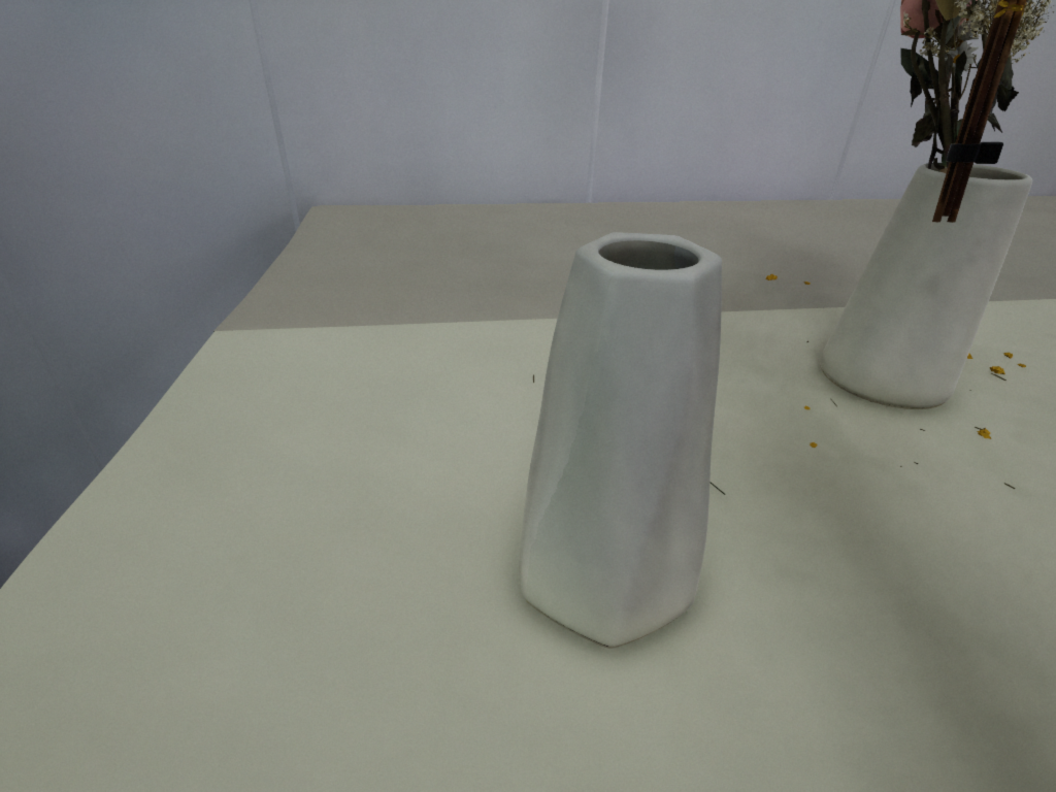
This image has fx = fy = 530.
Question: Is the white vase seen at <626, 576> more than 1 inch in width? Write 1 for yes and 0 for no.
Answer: 1

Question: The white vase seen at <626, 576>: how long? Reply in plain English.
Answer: The actual length of the white vase seen at <626, 576> is close to 5.9 inches.

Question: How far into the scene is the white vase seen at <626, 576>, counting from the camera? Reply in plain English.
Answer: The white vase seen at <626, 576> is at a depth of 7.3 inches.

